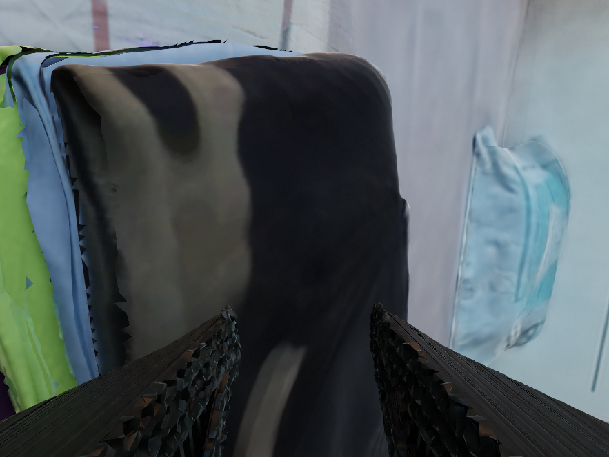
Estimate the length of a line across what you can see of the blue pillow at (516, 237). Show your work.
Actual span ≈ 66.3 cm
Endpoints: (503, 351), (528, 140)
Apparent span = √((528 − 503)² + (351 − 140)²) = 212 px
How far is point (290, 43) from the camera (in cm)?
36.0
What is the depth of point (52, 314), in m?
0.147
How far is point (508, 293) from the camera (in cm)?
109.2
